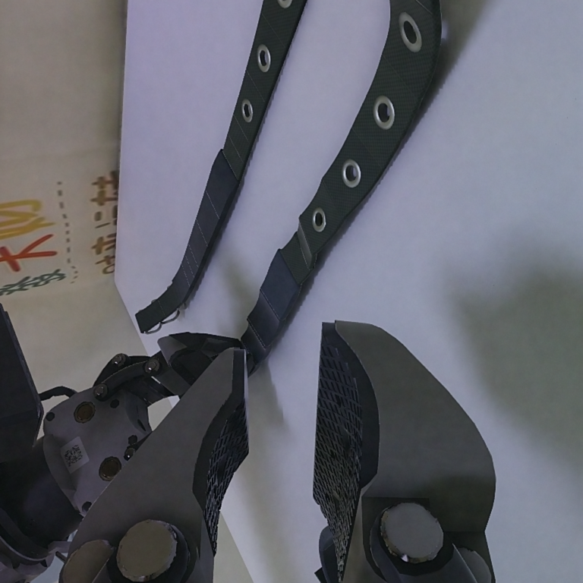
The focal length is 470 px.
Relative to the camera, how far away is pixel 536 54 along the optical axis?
0.104 meters

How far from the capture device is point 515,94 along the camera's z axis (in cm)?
11.1

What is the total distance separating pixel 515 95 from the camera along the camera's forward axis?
0.363 ft

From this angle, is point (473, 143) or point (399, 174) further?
point (399, 174)

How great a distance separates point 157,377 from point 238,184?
4.99 inches

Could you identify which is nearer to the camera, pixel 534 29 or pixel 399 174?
pixel 534 29

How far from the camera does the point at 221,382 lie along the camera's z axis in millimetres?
95

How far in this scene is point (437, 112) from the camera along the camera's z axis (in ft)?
0.427

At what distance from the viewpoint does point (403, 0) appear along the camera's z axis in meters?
0.110

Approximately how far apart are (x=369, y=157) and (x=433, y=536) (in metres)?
0.120

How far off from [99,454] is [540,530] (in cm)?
22.0

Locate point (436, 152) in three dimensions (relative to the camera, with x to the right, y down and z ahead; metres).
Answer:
(0.042, -0.040, 0.135)

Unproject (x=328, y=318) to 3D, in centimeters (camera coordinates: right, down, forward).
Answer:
(1.7, 1.2, 21.8)

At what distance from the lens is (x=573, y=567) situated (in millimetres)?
148

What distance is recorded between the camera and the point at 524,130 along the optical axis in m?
0.112

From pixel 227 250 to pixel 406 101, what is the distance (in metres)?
0.177

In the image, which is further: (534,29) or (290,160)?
(290,160)
